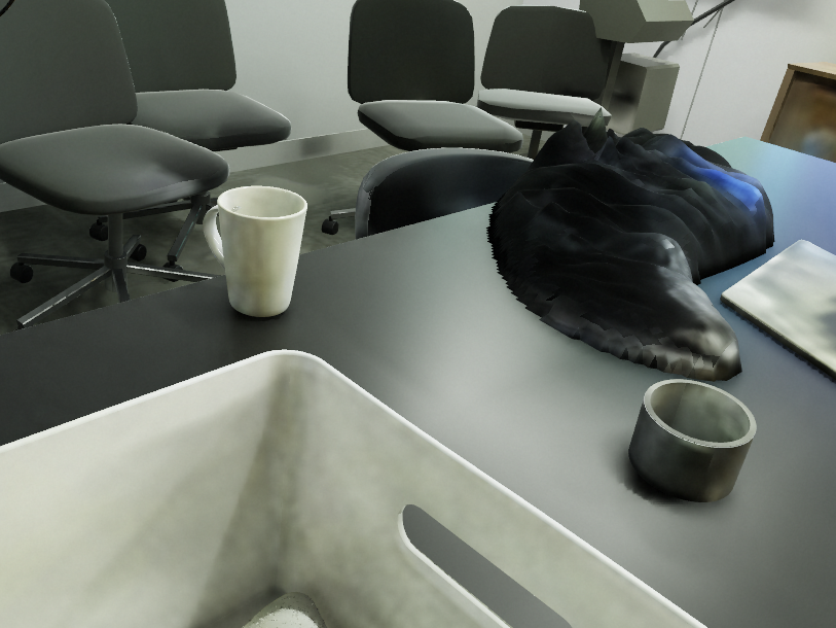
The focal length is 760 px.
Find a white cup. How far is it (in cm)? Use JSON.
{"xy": [271, 250], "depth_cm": 69.1}
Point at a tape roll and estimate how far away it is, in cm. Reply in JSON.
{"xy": [691, 440], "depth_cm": 55.0}
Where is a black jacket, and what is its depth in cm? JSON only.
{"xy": [629, 288], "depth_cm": 78.1}
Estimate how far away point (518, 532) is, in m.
0.31
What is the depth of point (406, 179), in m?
1.08
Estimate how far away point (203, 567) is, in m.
0.41
